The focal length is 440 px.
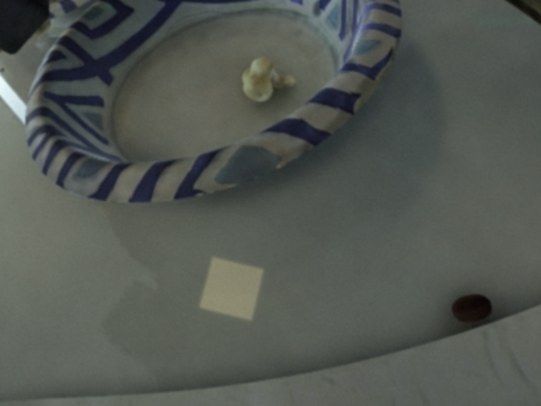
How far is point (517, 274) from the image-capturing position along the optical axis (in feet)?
0.37

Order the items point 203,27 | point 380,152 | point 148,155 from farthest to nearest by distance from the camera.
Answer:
point 203,27
point 148,155
point 380,152

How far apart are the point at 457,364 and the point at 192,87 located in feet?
0.49

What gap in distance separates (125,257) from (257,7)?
131 mm

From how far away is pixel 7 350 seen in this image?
0.14 m

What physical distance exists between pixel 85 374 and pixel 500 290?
5.11 inches

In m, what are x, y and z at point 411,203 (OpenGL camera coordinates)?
(0.045, 0.000, -0.134)

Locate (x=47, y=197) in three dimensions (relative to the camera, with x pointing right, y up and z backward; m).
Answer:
(-0.096, 0.001, -0.171)

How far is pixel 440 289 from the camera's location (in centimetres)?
11.8

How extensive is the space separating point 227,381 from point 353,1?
136 millimetres

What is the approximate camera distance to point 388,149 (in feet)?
0.48

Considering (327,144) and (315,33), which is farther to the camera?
(315,33)

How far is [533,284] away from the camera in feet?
0.36

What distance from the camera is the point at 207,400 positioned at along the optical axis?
0.370ft

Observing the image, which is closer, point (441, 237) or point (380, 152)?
point (441, 237)

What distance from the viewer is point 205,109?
0.17 meters

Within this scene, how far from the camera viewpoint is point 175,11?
0.644 ft
